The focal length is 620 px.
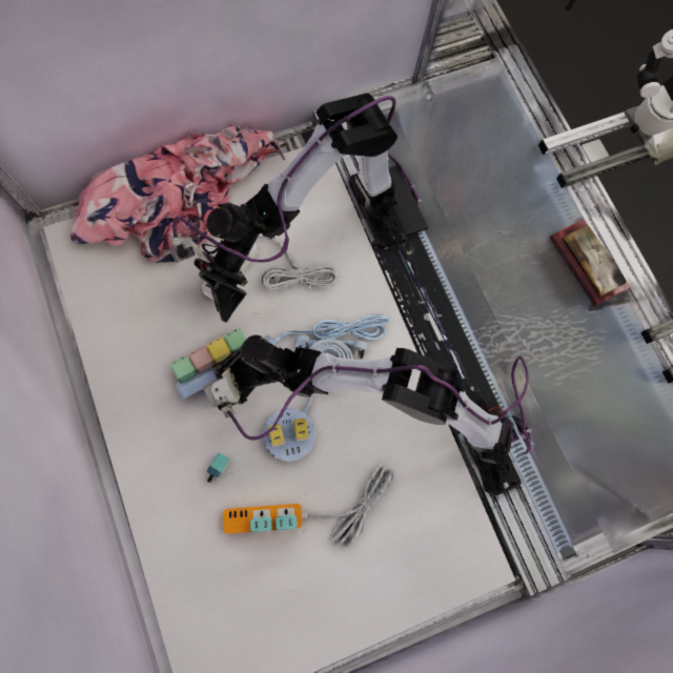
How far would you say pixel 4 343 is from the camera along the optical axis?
107.3 cm

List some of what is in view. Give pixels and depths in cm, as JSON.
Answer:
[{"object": "bundled power cord", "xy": [376, 321], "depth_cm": 140.5}, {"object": "red rectangular block", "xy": [557, 242], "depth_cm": 147.3}]

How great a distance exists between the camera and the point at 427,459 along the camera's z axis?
1340 mm

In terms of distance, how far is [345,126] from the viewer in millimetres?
1560

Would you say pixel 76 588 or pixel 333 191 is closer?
pixel 76 588

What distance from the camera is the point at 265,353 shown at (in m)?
1.123

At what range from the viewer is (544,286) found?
1462 mm

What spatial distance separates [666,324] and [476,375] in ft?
1.503

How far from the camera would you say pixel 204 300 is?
1.411m

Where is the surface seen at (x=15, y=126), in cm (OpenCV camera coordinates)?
(-63.8, -41.7, 122.8)

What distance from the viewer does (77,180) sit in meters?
1.457

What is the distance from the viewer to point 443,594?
1.265 m

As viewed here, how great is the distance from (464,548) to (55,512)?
795 mm

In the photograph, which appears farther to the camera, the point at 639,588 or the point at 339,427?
the point at 339,427

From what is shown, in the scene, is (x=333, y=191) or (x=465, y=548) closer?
(x=465, y=548)

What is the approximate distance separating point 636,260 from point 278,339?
2.903 feet

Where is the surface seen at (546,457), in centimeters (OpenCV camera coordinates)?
(45.9, 26.6, 135.1)

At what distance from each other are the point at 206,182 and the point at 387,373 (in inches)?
28.40
